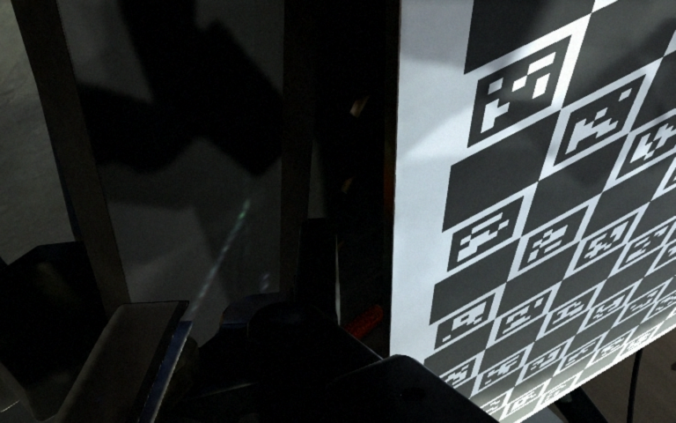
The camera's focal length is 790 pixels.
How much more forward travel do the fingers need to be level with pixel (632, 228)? 2.1 cm
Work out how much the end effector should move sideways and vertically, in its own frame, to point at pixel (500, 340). 0.5 cm right, then 4.2 cm down
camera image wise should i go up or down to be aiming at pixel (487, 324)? Down
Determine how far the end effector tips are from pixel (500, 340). 4.9 cm
